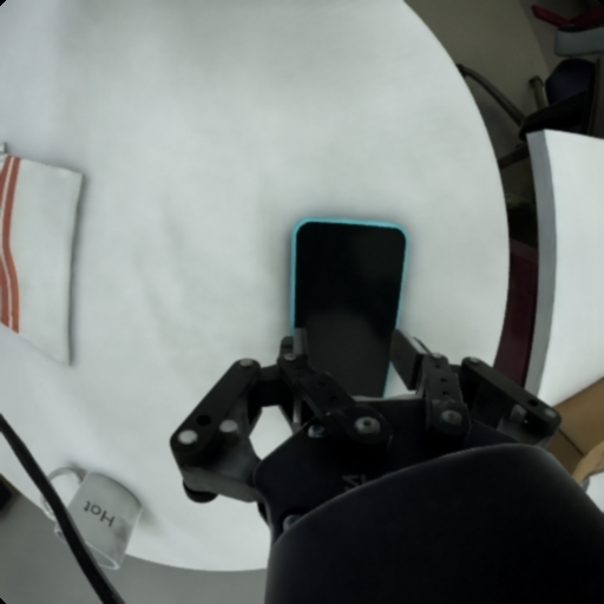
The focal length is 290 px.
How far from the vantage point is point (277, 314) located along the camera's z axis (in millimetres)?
189

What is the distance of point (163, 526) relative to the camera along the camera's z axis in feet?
0.91

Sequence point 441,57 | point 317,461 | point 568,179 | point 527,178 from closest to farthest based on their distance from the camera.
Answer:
point 317,461 < point 441,57 < point 568,179 < point 527,178

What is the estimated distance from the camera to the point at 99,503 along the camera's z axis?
20.9cm

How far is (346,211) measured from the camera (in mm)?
170

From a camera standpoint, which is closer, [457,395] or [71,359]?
[457,395]

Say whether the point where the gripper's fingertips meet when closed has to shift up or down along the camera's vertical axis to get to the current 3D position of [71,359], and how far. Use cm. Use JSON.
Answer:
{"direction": "down", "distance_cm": 2.7}

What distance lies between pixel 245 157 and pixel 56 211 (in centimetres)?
14.9

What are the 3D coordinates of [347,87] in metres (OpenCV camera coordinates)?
(0.028, -0.133, 0.146)

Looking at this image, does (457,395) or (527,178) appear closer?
(457,395)

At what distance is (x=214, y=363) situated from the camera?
0.20 m

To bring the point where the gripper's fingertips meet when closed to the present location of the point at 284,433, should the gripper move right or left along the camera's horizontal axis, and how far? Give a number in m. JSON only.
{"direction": "left", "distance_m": 0.042}

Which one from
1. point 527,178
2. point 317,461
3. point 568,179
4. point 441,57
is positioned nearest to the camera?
point 317,461

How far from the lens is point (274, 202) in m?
0.17

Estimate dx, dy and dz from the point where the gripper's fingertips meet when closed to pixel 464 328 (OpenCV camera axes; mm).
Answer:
(94, -4, 22)

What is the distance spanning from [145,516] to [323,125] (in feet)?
1.51

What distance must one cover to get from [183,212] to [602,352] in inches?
18.18

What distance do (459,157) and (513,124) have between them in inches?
43.58

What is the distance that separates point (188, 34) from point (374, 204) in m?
0.18

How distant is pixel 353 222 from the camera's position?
16.3 centimetres

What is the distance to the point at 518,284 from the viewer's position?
0.25 metres

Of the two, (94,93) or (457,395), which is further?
(94,93)

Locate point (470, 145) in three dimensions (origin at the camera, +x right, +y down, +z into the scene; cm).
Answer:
(11.5, -10.7, 15.6)

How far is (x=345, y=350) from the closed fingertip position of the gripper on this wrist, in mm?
16

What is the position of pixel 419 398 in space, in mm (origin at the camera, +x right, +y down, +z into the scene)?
(43, 36, 98)

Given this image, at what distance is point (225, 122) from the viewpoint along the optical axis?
15.1 centimetres

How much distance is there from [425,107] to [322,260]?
12.4 cm
